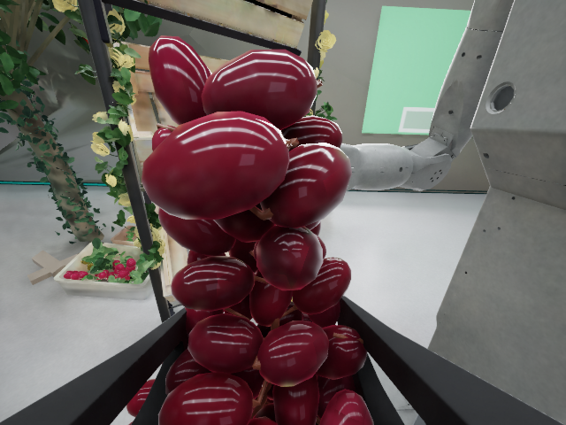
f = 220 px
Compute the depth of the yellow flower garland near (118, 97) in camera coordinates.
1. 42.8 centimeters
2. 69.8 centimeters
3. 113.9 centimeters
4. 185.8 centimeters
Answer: 1
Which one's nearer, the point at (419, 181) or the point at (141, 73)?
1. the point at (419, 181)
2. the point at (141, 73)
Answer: 1
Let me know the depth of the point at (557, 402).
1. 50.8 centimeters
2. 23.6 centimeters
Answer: 2
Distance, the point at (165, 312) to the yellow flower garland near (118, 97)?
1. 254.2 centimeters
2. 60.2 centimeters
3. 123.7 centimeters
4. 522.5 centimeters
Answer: 2
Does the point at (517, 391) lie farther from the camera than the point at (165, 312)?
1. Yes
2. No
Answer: 2
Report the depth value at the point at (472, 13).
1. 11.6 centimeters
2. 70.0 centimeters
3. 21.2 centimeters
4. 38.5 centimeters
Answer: 4
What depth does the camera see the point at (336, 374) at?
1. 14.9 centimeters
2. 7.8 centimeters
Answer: 2
